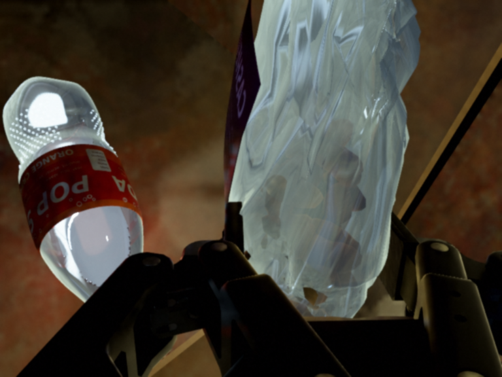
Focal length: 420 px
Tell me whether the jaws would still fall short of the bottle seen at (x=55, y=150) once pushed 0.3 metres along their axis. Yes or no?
No.
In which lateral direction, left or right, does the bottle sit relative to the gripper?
For the bottle, it's left.
